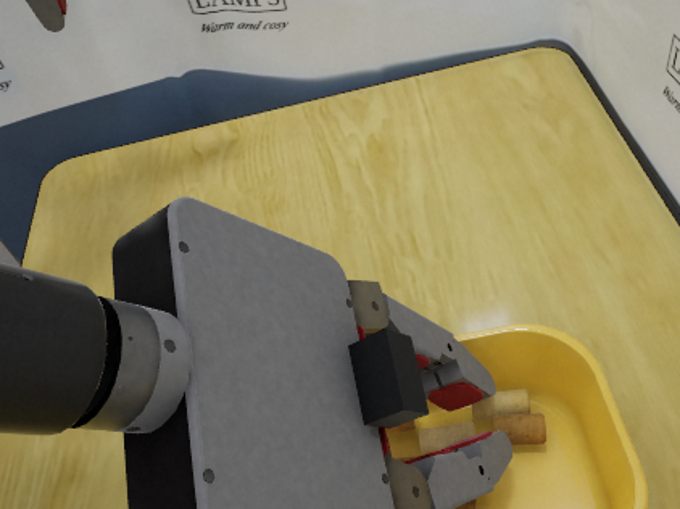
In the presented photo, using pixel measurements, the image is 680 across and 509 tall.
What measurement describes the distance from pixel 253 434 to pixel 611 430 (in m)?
0.25

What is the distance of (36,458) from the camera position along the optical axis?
555 millimetres

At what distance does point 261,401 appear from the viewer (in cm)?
27.6

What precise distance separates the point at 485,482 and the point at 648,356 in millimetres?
190

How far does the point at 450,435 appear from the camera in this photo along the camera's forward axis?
47.0 cm

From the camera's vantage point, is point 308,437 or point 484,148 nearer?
point 308,437

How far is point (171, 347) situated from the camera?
0.25 meters

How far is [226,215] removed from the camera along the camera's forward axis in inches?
12.21

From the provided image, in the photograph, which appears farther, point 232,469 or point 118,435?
point 118,435

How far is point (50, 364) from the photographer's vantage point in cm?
21.0

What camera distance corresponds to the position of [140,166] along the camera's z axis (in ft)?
2.61

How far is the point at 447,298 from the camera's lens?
58.1cm

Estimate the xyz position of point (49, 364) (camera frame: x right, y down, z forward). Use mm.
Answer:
(-85, 33, 210)

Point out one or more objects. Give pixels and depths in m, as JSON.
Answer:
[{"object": "brown cork", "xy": [534, 429], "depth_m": 0.460}]

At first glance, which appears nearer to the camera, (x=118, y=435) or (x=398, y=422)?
(x=398, y=422)

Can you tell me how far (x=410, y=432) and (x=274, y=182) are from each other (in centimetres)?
32.7

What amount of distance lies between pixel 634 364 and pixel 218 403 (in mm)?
359

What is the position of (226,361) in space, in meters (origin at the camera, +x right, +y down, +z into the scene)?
(-0.043, 0.041, 0.270)
